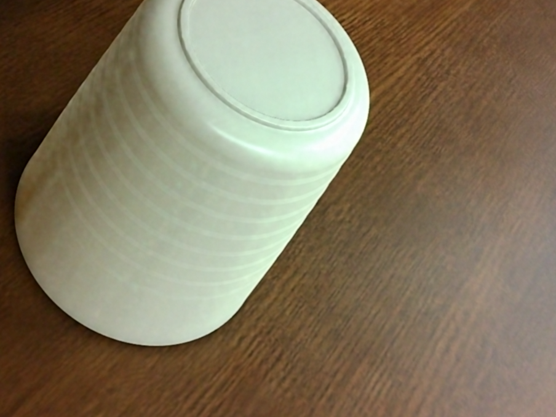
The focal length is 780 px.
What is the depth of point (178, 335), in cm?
21.3
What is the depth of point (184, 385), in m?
0.214
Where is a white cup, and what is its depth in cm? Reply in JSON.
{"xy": [248, 123], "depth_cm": 15.6}
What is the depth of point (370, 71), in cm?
31.4
